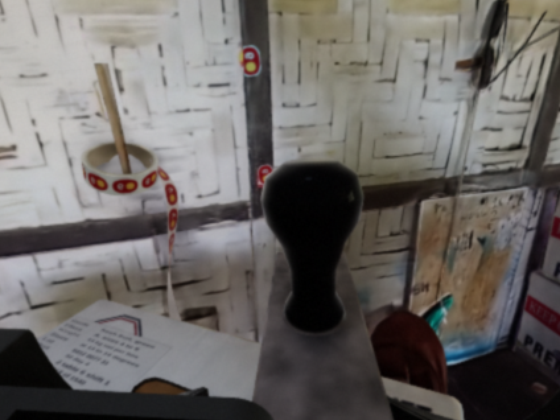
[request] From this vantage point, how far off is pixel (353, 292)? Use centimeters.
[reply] The camera is 14.5 centimeters from pixel (353, 292).
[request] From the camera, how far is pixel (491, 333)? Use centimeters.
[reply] Maybe 92.2 centimeters.
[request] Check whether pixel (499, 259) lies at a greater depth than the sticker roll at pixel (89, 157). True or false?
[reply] true
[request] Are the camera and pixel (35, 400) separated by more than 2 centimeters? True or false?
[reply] true
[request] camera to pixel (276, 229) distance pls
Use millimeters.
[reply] Its depth is about 108 millimeters.
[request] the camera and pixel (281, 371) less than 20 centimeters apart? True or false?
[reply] true
